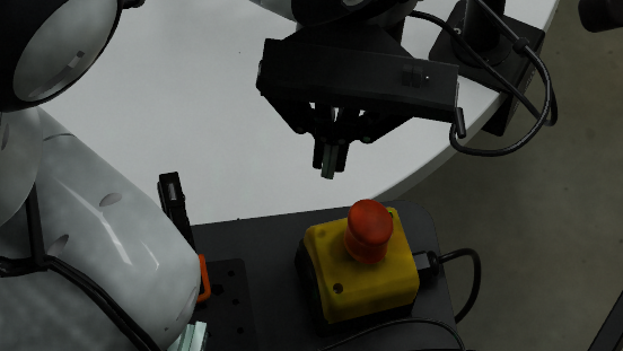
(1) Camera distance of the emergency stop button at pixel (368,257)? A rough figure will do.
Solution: 6 feet
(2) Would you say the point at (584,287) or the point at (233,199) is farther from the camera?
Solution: The point at (584,287)
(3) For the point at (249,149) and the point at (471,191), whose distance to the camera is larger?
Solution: The point at (471,191)
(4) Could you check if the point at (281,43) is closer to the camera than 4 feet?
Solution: No
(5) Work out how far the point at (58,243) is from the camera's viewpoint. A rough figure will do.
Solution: 5 feet
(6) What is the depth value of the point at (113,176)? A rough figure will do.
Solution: 5 feet
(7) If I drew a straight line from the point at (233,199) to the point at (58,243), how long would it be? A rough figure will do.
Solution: 2 feet
